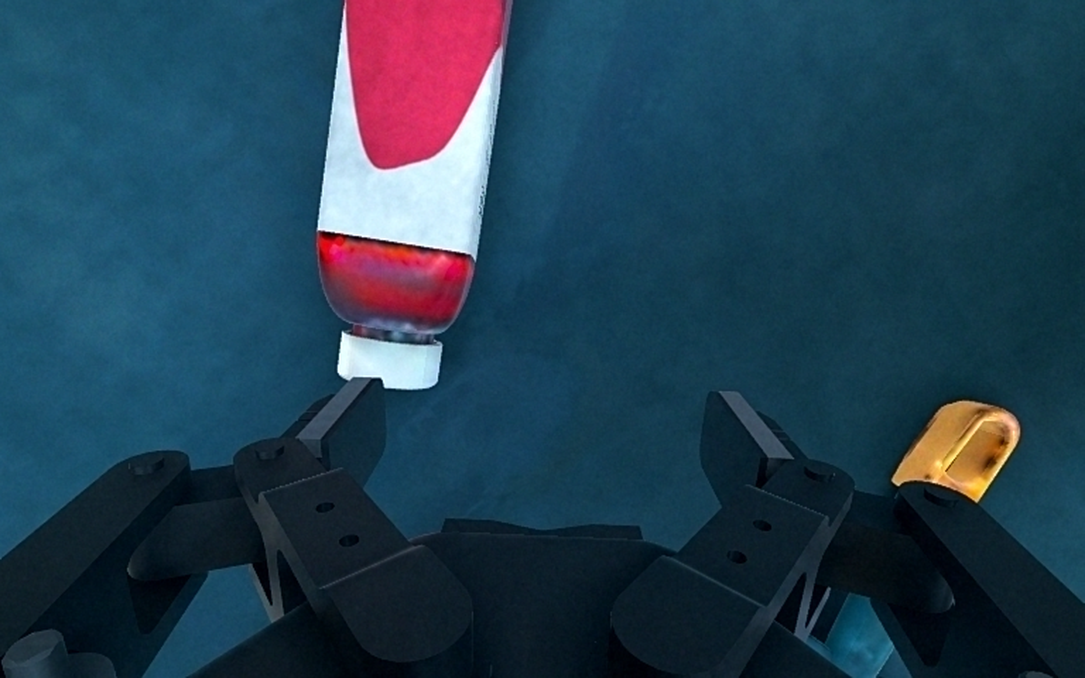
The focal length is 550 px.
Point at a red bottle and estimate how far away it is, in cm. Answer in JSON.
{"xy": [387, 163], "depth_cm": 18.4}
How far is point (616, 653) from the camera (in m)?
0.055
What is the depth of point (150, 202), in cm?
22.9
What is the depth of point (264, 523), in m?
0.082
